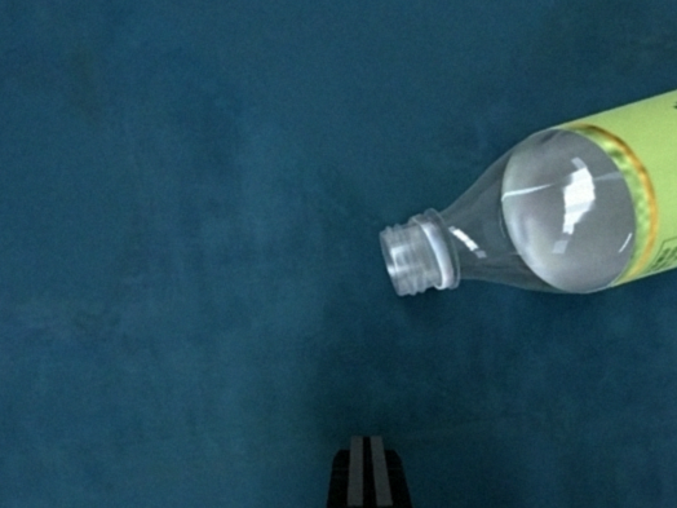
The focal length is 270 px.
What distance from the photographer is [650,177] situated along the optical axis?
2.59 inches

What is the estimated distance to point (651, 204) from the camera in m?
0.07

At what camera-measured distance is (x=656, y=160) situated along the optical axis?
0.07 metres

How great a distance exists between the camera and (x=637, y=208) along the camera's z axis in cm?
6.6

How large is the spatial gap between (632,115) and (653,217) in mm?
33

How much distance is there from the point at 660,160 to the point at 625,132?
12mm

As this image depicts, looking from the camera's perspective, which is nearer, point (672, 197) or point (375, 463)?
point (672, 197)

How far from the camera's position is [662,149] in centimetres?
6.7

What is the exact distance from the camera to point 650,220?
0.07 m

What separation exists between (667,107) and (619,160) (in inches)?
1.14

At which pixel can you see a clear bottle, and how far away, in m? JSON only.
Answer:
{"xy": [549, 224], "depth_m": 0.074}

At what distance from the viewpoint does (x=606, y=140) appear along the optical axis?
0.235ft

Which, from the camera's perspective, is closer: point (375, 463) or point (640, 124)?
point (640, 124)

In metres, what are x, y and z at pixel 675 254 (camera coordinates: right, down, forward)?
(0.100, 0.000, 0.071)

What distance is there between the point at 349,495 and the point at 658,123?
0.15m

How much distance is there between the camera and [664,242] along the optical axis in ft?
0.22

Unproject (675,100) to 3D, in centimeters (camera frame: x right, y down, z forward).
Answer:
(10.4, -4.6, 7.6)
